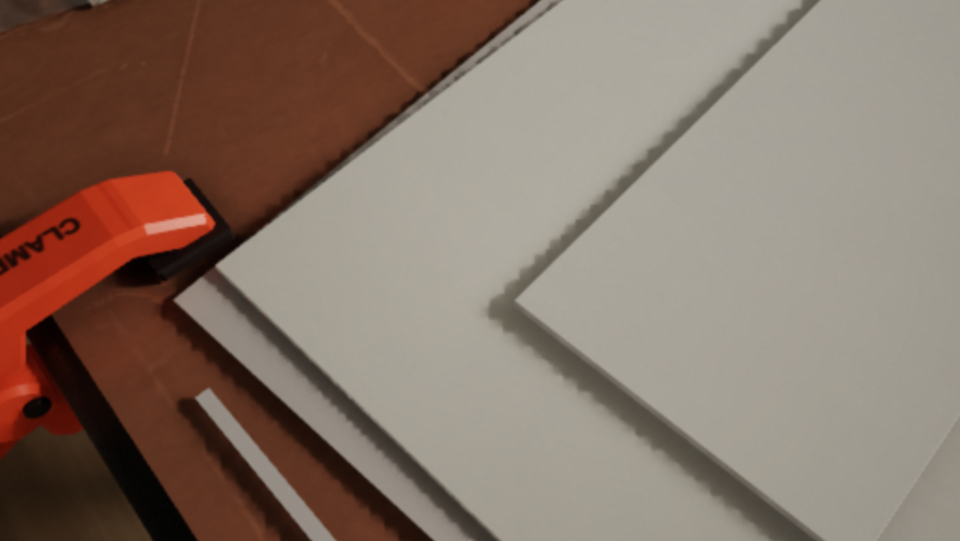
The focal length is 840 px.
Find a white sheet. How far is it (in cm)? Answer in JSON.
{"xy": [244, 320], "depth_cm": 22.7}
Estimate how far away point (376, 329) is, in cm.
22.2
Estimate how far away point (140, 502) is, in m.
0.21
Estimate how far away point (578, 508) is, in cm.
19.8
